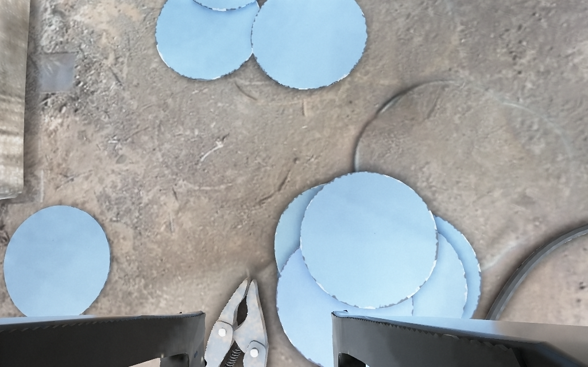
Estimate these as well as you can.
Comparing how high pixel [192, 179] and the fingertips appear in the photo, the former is higher.
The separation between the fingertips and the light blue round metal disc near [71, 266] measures 28.4 cm.
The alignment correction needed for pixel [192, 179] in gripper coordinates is 9.5 cm left and 6.6 cm up.
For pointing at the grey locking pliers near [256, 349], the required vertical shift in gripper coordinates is down.
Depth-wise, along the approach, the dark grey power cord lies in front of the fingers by 13.3 cm.
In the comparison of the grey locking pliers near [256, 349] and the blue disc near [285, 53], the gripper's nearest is the grey locking pliers.
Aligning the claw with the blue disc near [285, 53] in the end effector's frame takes 0.1 cm left and 19.4 cm up.
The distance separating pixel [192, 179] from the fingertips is 20.9 cm.
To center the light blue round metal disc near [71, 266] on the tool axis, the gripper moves 21.7 cm left and 2.1 cm down.
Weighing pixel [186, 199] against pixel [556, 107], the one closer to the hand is pixel [186, 199].
